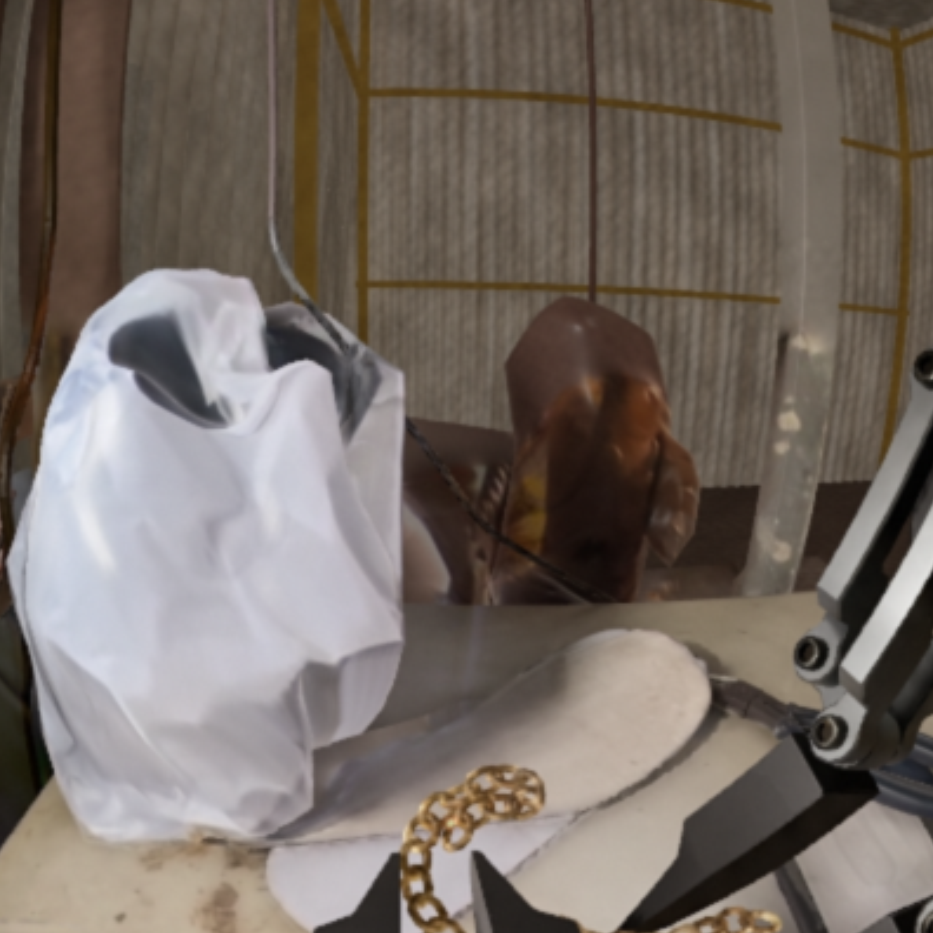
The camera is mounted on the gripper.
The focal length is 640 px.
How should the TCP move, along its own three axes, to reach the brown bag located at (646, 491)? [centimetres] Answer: Right: 18.8 centimetres, up: 6.0 centimetres, forward: 37.9 centimetres.
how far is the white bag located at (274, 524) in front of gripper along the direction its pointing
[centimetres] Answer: 7.9 centimetres.
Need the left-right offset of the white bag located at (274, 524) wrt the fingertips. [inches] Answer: Left: 1.8 inches.
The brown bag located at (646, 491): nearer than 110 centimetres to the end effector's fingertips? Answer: Yes.
